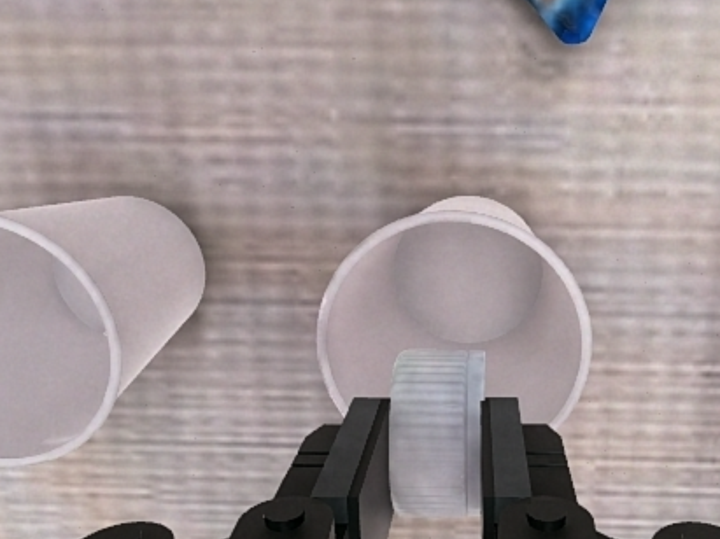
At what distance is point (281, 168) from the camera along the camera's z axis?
0.270 metres

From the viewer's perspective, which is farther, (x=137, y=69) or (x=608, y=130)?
(x=137, y=69)

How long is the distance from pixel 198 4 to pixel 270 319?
107 mm

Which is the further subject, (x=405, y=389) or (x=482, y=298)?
(x=482, y=298)

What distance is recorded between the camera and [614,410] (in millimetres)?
269

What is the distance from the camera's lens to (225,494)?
12.05 inches

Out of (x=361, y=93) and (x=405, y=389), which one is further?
(x=361, y=93)

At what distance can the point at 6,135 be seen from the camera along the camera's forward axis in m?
0.285

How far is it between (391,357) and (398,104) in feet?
0.278

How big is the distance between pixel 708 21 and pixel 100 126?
203 mm

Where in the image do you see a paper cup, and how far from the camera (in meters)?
[60, 305], 0.284 meters

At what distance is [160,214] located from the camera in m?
0.269

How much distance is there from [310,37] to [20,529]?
0.735ft

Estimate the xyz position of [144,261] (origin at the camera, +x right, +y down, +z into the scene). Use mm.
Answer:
(-61, -2, 235)

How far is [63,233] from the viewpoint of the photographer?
211 mm

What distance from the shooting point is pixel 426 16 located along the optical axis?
248 mm

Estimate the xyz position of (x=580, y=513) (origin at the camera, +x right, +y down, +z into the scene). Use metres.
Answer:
(0.028, 0.031, 0.094)

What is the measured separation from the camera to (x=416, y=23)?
0.250 m
